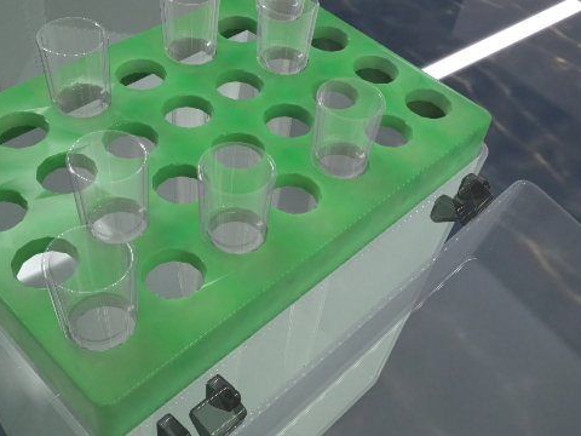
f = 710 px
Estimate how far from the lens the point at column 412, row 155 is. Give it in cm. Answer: 16.8
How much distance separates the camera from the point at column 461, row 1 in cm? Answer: 48.3
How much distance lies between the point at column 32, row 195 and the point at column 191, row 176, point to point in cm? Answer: 3.4
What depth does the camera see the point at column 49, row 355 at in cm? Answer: 12.5
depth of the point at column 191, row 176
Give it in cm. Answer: 16.1
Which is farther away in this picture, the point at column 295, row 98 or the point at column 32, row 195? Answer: point at column 295, row 98
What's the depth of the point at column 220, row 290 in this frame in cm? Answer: 13.7
